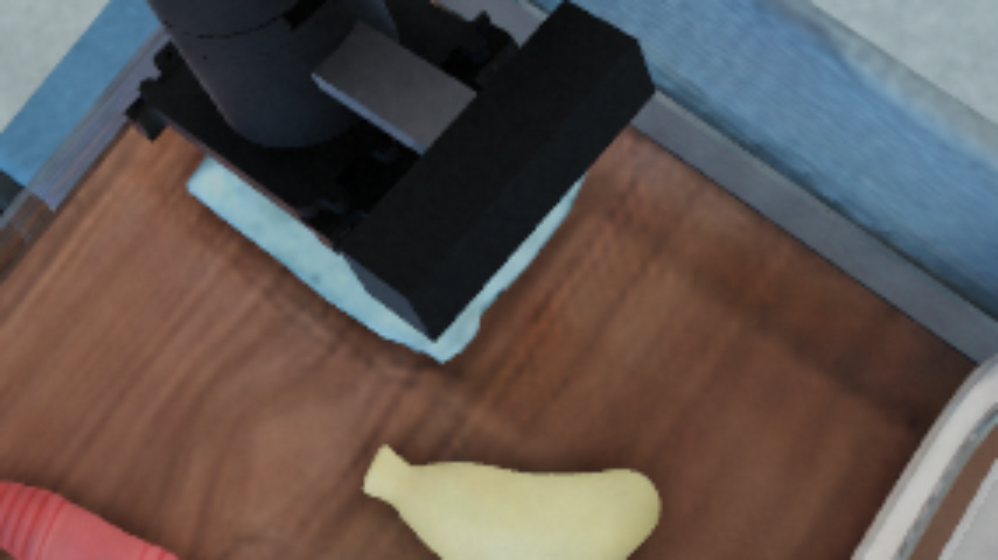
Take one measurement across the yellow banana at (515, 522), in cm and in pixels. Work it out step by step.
Actual size ~ 8.1 cm
Endpoints: (396, 510), (647, 536)
Apparent size = sqrt((647 - 396)**2 + (536 - 510)**2) = 252 px
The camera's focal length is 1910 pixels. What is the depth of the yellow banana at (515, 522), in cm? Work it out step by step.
Depth = focal length * actual size / apparent size = 1910 * 8.1 / 252 = 61.4 cm
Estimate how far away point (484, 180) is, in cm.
48.0
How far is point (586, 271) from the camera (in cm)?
66.5
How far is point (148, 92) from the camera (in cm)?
57.6
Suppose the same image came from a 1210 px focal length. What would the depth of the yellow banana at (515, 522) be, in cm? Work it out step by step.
Depth = focal length * actual size / apparent size = 1210 * 8.1 / 252 = 38.9 cm
